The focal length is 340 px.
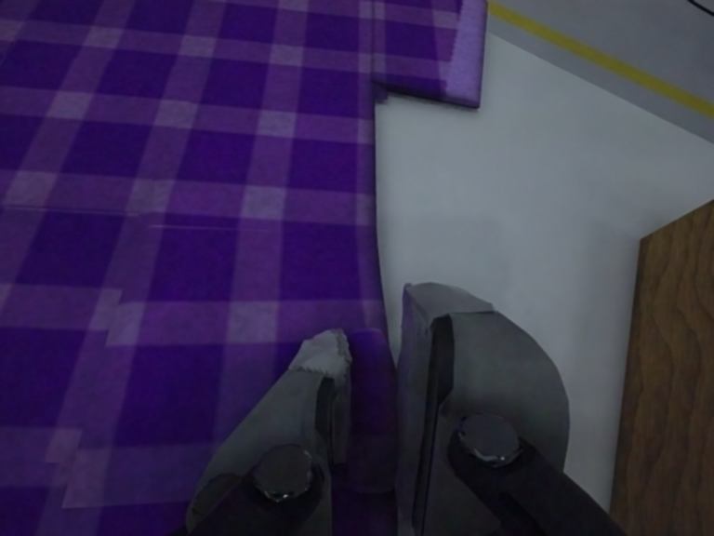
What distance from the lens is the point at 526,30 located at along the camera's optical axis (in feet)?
4.676

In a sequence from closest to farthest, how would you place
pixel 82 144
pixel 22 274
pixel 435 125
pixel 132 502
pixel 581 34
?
pixel 132 502, pixel 22 274, pixel 82 144, pixel 435 125, pixel 581 34

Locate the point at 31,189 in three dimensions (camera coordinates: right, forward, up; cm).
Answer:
(-11.3, 11.8, 2.7)

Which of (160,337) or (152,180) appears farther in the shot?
(152,180)

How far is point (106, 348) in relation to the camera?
0.326 feet

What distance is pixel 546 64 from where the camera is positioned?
0.597 feet

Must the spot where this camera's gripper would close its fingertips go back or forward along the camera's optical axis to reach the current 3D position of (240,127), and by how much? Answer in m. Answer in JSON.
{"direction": "forward", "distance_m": 0.036}

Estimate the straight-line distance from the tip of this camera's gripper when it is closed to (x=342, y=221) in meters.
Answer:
0.046

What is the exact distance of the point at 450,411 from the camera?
54 millimetres

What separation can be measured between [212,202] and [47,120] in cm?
7.5

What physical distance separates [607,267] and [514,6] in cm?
187.8

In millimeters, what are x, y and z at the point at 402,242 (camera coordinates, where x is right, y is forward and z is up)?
(17, 131, 10)

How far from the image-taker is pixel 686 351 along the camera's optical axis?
10.1 centimetres

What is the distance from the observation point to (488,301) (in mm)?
125

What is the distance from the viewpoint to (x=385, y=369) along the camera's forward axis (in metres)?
0.085

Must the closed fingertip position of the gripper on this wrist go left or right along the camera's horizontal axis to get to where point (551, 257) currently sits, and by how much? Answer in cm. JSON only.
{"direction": "right", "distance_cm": 7.3}

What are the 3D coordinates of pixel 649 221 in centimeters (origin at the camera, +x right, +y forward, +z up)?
(12.6, 14.7, 2.0)

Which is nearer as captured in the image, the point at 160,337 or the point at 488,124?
the point at 160,337

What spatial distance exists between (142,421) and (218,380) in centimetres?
2.1

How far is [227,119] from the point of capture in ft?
0.453

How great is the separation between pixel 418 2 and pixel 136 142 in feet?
0.529

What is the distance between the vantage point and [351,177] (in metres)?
0.131

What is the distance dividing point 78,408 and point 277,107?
125 millimetres

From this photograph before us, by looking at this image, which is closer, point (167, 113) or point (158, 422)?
point (158, 422)

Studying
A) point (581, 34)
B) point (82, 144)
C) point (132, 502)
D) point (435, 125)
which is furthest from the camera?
point (581, 34)

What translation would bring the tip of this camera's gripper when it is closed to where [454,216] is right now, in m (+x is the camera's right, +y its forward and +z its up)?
(0.035, 0.037, 0.044)

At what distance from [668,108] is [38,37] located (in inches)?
72.05
